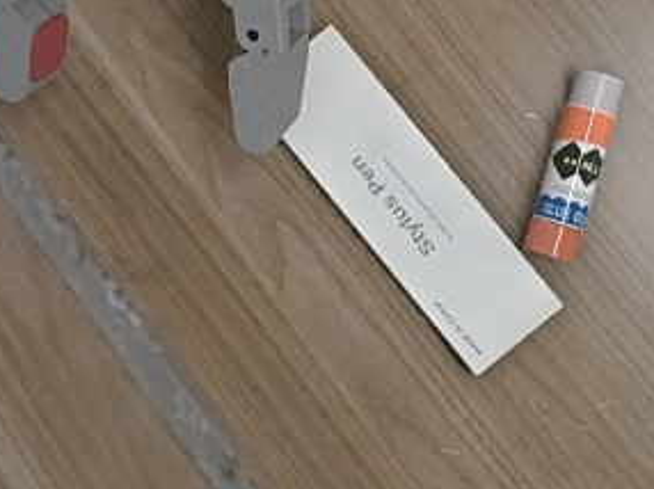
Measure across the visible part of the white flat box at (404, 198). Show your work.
True span ~ 5.8 cm
Edge pixels: (361, 235), (447, 164)
Span in the image = sqrt((447 - 361)**2 + (235 - 164)**2) = 112 px
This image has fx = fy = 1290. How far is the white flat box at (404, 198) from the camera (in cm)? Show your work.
Depth = focal length * true span / span in the image = 1290 * 5.8 / 112 = 66.8 cm
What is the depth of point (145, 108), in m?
0.696
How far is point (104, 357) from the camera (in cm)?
69.5
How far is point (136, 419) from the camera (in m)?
0.693
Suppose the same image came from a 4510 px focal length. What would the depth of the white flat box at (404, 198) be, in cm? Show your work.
Depth = focal length * true span / span in the image = 4510 * 5.8 / 112 = 233.6 cm
